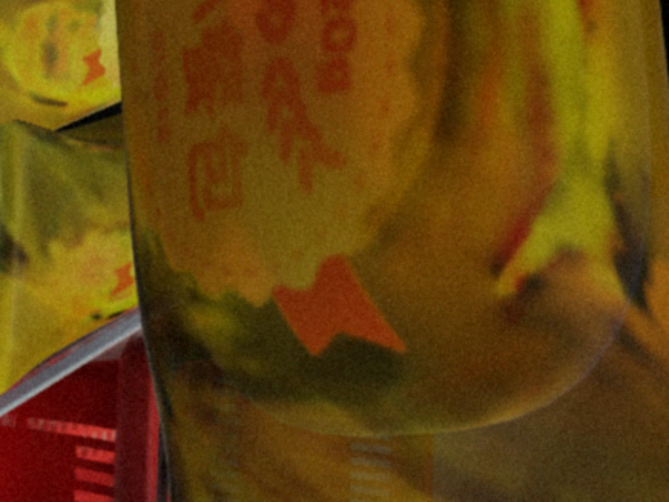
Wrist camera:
the spot at pixel (x=42, y=422) distance to camera: 933 millimetres
the spot at pixel (x=148, y=464) range from camera: 653 millimetres
distance the spot at pixel (x=134, y=352) to the spot at pixel (x=79, y=455): 357 millimetres
the spot at pixel (x=77, y=384) depth from viewpoint: 718 millimetres
